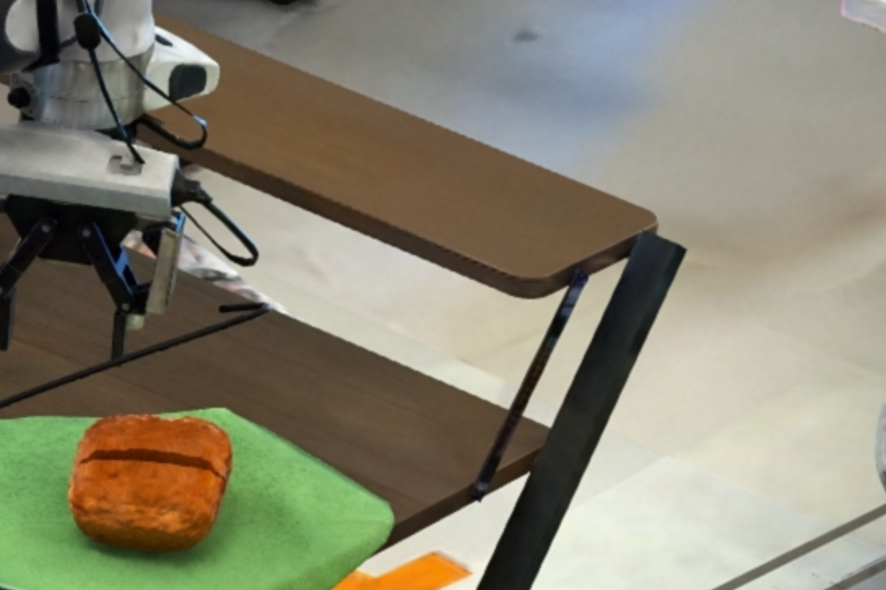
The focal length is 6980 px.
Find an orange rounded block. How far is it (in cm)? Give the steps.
Position in the image: (122, 499)
Endpoints: (69, 479), (225, 486)
Span in pixels = √((225 - 69)² + (486 - 479)²) = 156 px
True span ≈ 9.9 cm
Depth = focal length × true span / span in pixels = 6980 × 9.9 / 156 = 443.0 cm
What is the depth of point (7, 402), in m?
3.841
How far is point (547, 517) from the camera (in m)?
4.567
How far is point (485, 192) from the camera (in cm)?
462.4
